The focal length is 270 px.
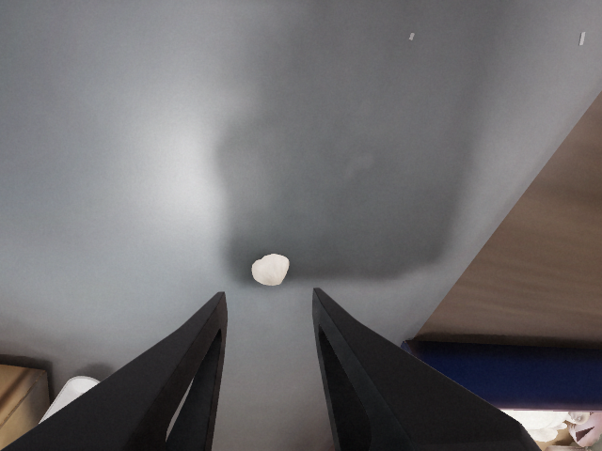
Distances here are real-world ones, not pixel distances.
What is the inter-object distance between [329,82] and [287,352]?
149mm

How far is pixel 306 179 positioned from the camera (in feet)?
0.388

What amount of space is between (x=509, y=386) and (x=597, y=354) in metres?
0.083

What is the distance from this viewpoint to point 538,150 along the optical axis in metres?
0.125

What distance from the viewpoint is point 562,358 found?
0.595ft

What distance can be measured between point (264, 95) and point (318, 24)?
29mm

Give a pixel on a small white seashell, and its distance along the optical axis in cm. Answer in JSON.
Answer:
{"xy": [278, 266], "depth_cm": 13.1}

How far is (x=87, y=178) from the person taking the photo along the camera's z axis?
106 millimetres

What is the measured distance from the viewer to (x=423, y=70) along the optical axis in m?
0.105

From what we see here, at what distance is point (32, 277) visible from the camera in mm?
124

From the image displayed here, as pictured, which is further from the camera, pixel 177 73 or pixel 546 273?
pixel 546 273

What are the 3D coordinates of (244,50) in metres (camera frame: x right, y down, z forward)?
(-0.021, -0.062, 0.094)

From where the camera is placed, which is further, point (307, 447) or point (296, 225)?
point (307, 447)

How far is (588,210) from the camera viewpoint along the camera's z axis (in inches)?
5.66

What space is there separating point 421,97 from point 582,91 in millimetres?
64

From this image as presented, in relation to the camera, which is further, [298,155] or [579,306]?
[579,306]

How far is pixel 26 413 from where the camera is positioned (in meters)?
0.143

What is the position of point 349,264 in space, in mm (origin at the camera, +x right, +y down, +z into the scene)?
(24, 20, 142)
